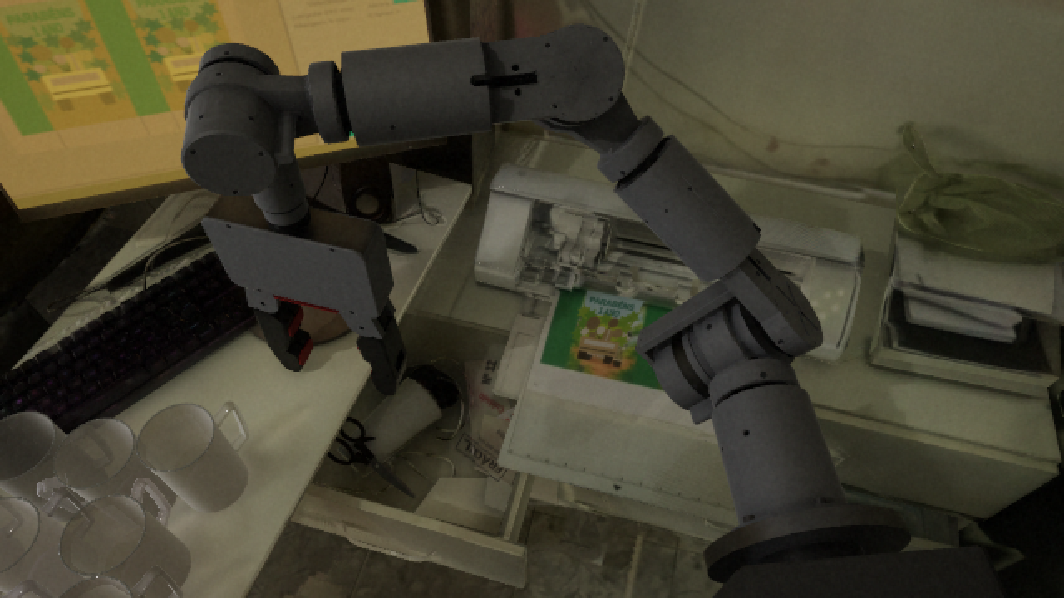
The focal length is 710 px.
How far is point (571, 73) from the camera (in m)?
0.558
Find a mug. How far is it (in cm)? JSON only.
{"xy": [95, 539], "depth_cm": 73.6}
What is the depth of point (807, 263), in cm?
106.9
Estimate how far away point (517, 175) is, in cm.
112.9
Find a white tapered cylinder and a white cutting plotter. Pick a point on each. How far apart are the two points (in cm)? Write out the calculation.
White tapered cylinder: at (399, 417), depth ≈ 111.7 cm
White cutting plotter: at (591, 220), depth ≈ 109.0 cm
Gap across the image ≈ 43.1 cm
Depth gap = 111.7 − 109.0 = 2.7 cm
Total distance = √(gap across the image² + depth gap²) = √(43.1² + 2.7²) = 43.2 cm
